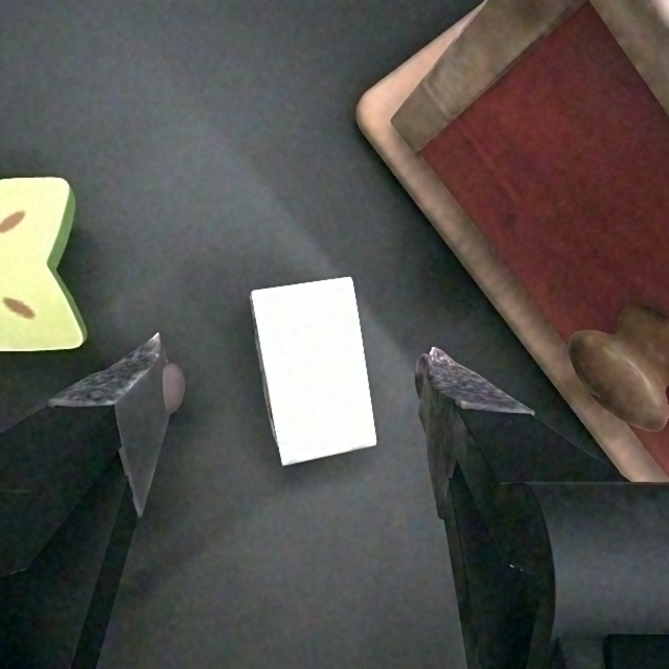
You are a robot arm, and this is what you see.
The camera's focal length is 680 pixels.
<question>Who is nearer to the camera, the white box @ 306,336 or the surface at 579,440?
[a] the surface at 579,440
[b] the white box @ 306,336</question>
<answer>b</answer>
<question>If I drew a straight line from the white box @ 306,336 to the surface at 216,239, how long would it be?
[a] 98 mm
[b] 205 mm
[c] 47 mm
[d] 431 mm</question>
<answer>c</answer>
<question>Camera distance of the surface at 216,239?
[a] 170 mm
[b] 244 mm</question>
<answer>a</answer>
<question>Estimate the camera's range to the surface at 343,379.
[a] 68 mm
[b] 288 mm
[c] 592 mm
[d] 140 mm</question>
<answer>d</answer>
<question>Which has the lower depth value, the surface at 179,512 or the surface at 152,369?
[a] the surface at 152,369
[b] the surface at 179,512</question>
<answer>a</answer>
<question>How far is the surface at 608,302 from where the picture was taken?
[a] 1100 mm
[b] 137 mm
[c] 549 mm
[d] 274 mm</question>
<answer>b</answer>
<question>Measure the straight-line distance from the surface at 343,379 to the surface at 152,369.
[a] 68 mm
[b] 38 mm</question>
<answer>b</answer>
